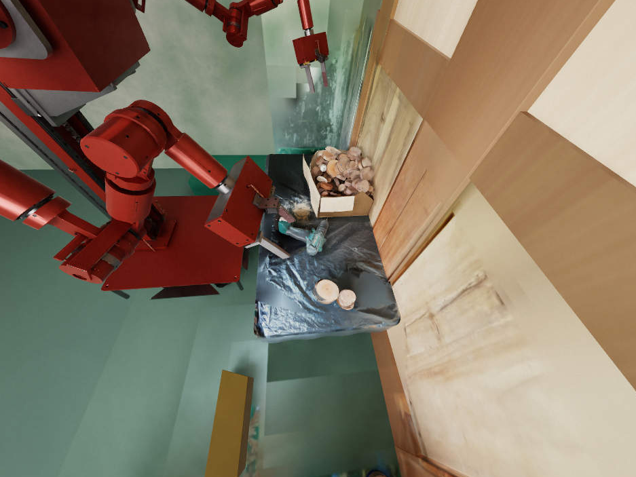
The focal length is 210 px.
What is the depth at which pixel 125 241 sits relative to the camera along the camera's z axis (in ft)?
1.343

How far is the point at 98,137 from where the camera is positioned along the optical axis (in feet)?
0.716

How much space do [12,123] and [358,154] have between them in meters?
1.196

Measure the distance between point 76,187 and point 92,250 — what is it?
662 mm

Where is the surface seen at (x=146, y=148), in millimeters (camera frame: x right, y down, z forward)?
(-207, -111, 254)

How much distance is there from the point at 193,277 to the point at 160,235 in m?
0.314

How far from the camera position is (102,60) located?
45.0 cm

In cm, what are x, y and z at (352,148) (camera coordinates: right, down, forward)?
(19.0, -49.2, 111.9)

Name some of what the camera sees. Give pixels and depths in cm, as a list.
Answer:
- large wooden disc [322,290]: 78.8 cm

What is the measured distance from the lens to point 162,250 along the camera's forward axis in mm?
1040

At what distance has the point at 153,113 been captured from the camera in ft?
0.885

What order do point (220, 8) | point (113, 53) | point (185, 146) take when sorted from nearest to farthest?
point (185, 146), point (113, 53), point (220, 8)

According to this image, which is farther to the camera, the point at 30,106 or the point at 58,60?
the point at 30,106

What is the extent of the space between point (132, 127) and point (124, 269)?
1.017 metres

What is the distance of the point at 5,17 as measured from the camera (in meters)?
0.317

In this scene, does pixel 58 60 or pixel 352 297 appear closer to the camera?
pixel 58 60

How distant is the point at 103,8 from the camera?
0.454 metres

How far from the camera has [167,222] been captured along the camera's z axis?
1114 millimetres
